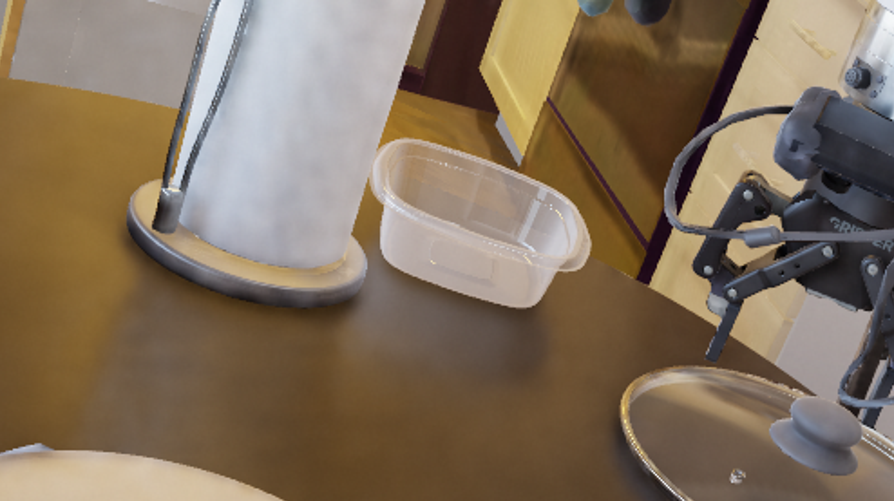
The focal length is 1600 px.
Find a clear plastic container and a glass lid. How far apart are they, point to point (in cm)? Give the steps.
Clear plastic container: pixel (464, 203), depth: about 130.2 cm
Glass lid: pixel (779, 445), depth: about 109.1 cm
Offset in the image plane: about 30.1 cm
Depth offset = 130.2 - 109.1 = 21.1 cm
Total distance = sqrt(offset in the image plane^2 + depth offset^2) = sqrt(30.1^2 + 21.1^2) = 36.8 cm
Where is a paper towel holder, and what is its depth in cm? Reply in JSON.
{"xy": [149, 212], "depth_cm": 108.5}
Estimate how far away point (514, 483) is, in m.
0.984
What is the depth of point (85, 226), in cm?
107.2
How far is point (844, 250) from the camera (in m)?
0.839
